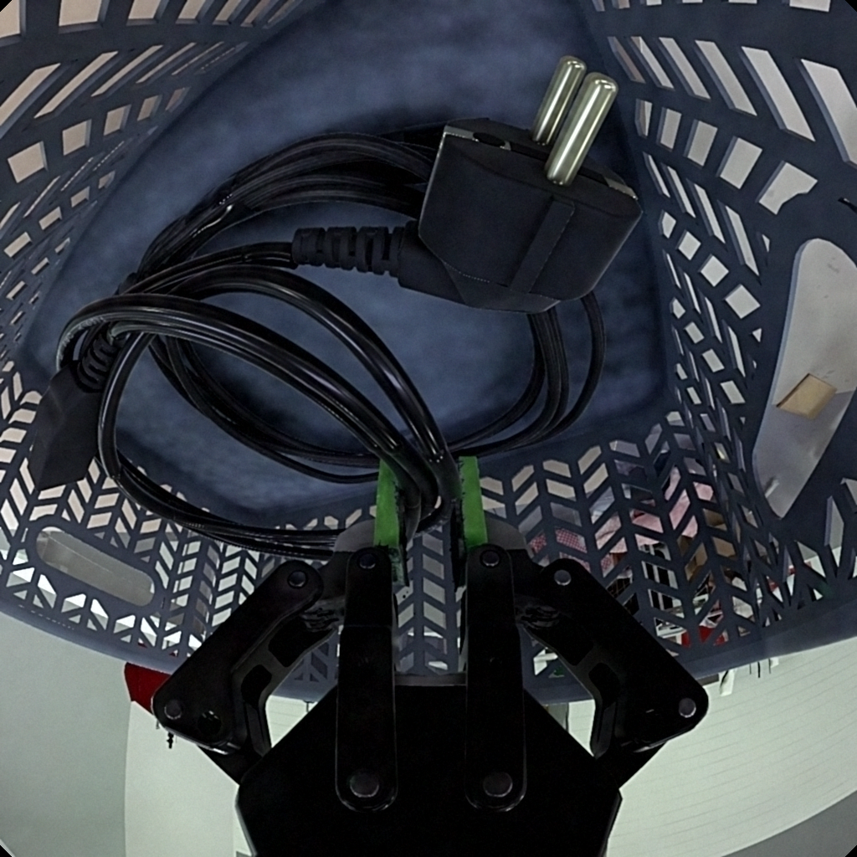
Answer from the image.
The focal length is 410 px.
- how far from the blue-grey plastic basket @ (272, 62) are the gripper tips right now
Give it in inches. No need to be exact. Reply in plain English.
- My estimate: 6 in.
